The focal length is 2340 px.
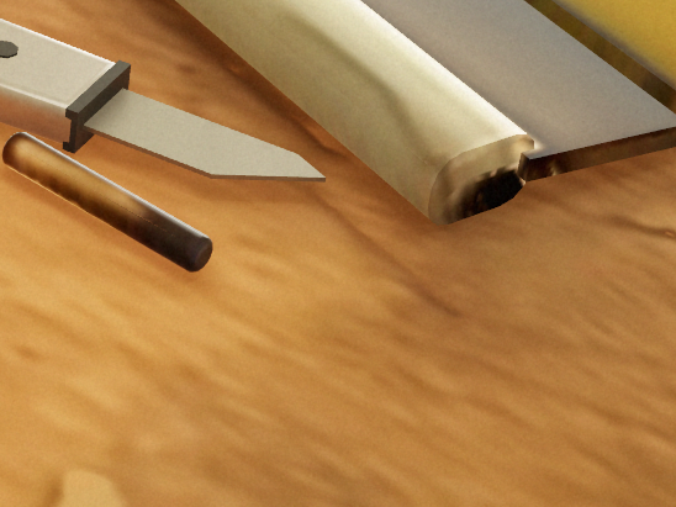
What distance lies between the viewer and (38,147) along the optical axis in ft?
1.09

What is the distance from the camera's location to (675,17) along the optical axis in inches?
15.18

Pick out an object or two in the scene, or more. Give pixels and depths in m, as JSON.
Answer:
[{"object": "brown black pin", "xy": [120, 217], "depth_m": 0.326}, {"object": "long cream bar", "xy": [458, 98], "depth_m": 0.346}]

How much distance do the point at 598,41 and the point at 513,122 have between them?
37mm

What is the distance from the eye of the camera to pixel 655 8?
15.26 inches

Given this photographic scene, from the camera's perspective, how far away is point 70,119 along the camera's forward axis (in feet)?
1.12

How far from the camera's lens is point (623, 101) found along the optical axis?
14.31 inches

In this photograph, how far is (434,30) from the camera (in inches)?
14.60

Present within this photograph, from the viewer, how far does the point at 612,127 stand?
35.6 cm

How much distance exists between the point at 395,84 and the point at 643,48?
52 millimetres

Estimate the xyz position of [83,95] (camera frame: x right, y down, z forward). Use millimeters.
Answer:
(-37, -23, 343)

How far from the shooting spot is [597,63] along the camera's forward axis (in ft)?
1.22

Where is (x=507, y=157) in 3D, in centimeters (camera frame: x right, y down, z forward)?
(2.5, -1.4, 34.2)

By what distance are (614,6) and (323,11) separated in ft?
0.18
